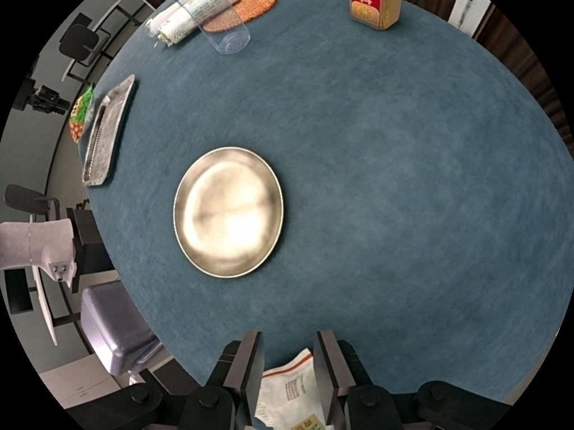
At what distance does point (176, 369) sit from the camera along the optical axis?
0.993 feet

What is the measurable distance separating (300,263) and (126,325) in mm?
471

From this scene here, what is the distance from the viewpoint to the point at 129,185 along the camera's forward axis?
0.880ft

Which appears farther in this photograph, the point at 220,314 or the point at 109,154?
the point at 109,154

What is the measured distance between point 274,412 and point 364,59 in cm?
37.6

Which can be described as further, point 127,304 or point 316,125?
point 127,304

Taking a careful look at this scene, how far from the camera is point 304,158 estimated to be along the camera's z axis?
7.65 inches

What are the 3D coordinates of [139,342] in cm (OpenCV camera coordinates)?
(-34.8, 30.1, 32.4)

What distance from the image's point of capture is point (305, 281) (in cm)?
18.9

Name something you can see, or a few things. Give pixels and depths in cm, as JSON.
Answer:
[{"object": "snack bag", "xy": [81, 116], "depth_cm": 32.4}, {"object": "silver metal tray", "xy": [105, 120], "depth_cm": 32.1}, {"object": "plate", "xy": [218, 216], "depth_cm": 21.5}, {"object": "clear water bottle", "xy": [216, 21], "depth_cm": 15.9}]

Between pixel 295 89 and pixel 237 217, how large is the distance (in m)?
0.157

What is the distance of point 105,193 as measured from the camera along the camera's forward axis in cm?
29.5

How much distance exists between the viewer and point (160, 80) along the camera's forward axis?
268 mm

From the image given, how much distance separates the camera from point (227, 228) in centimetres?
21.2

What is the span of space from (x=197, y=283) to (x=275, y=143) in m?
0.187

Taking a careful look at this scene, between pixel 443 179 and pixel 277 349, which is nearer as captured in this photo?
pixel 443 179

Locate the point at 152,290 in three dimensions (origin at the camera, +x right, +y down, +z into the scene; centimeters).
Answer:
(-20.3, 11.4, 24.5)

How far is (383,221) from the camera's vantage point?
6.82 inches
